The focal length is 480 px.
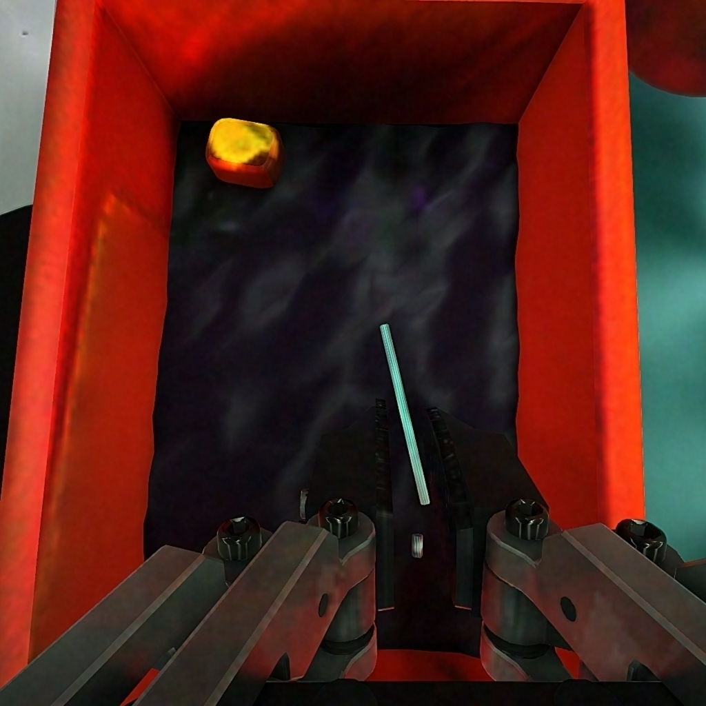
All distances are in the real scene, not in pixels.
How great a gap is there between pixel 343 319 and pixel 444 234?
0.133 ft

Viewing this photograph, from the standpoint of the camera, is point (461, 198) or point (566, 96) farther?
point (461, 198)

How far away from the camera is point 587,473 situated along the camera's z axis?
0.101m

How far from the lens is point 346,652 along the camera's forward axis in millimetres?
66

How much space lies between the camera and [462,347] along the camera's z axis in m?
0.144

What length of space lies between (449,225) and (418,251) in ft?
0.042

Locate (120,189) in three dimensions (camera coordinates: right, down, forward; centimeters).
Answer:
(-6.1, -4.3, 12.5)

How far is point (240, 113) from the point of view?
0.500 ft

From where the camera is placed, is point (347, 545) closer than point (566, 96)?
Yes

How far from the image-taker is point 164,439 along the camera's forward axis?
5.76 inches

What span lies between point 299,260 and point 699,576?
4.87 inches

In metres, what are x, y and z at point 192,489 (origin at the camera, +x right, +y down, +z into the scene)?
(-0.047, 0.040, 0.142)

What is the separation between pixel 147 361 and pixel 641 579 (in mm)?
131

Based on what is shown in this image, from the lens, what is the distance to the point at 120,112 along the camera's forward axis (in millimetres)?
125

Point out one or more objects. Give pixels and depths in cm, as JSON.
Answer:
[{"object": "thin pale rod", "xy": [418, 467], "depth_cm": 13.6}]

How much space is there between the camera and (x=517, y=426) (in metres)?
0.141

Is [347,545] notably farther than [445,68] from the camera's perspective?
No

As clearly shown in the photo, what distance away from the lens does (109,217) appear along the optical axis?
12.1 centimetres
